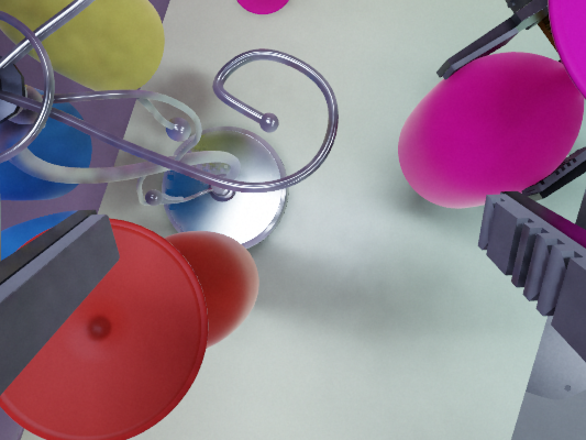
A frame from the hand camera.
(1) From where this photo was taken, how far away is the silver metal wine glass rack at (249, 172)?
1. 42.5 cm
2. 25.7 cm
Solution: 1. 42.5 cm
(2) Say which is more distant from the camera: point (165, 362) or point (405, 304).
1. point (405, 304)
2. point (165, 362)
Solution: 1. point (405, 304)
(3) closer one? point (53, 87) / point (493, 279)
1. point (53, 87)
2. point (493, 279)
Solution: 1. point (53, 87)
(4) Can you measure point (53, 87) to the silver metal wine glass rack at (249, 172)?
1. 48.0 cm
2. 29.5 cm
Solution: 2. 29.5 cm
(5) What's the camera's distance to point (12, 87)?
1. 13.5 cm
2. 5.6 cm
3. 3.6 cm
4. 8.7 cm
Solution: 1. 13.5 cm
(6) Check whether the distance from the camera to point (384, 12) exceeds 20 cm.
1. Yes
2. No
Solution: 1. Yes
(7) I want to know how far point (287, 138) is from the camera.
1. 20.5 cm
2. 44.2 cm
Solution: 2. 44.2 cm
